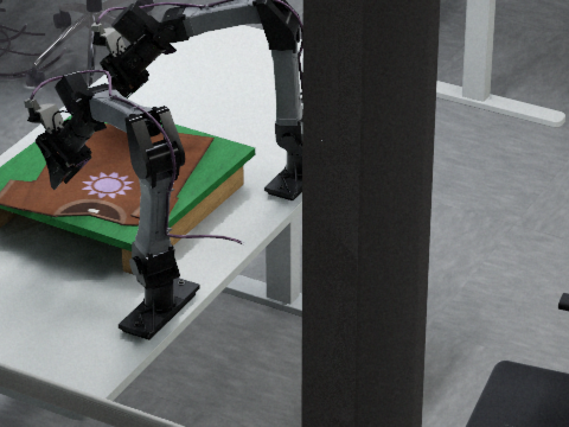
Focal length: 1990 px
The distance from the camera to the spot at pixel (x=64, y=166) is 13.9 feet.
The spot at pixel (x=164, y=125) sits 13.0 feet from the camera.
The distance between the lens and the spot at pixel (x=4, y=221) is 14.7 feet.
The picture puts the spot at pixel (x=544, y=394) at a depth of 14.3 feet.
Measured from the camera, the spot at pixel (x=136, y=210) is 14.2 feet away.
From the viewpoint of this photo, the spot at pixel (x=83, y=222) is 14.1 feet away.
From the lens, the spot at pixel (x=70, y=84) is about 13.7 feet away.
